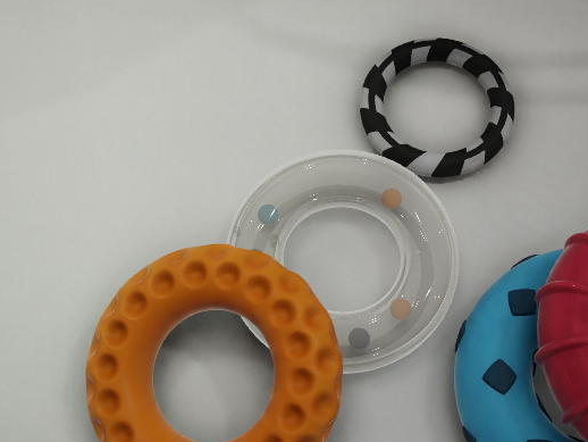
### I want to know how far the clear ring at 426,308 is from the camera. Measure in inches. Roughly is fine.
15

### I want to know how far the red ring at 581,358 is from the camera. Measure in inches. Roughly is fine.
13

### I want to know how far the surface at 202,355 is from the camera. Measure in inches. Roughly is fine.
16

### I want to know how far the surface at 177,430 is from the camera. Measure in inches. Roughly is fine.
15

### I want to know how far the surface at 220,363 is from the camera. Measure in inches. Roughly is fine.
16

